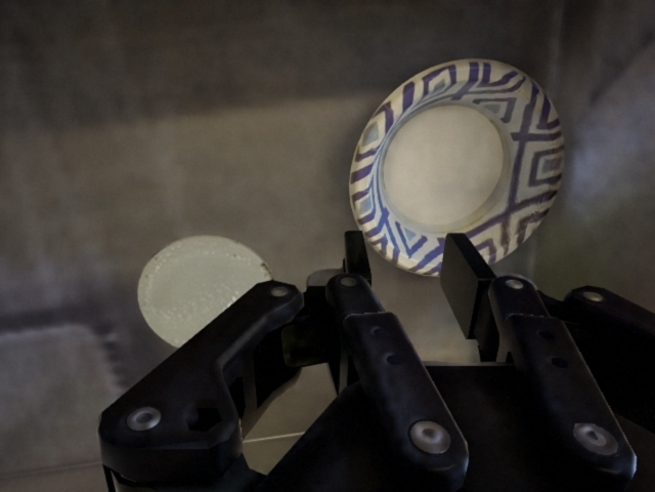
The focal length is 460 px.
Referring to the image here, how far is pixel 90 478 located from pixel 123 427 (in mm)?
437

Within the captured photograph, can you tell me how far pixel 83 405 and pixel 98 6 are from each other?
1.067ft

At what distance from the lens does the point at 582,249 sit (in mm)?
320

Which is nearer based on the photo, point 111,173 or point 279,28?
point 279,28

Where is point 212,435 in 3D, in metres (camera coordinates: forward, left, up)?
(0.074, 0.019, -0.031)

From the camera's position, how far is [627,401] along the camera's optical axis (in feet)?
0.378

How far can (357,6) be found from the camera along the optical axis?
29.7cm

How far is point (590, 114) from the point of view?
29.4cm

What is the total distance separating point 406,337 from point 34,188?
12.89 inches

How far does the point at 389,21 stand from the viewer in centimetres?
30.2

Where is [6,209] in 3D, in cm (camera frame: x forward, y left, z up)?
(32.9, 23.0, 2.6)

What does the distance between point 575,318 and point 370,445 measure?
0.235ft

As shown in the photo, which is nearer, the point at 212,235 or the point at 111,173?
the point at 111,173

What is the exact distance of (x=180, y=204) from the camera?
34.0cm

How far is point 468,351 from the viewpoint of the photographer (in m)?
0.427

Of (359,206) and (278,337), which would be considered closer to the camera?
(278,337)

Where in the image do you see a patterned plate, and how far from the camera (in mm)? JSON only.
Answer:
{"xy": [478, 126], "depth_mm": 336}

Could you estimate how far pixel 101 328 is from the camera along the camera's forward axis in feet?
1.241
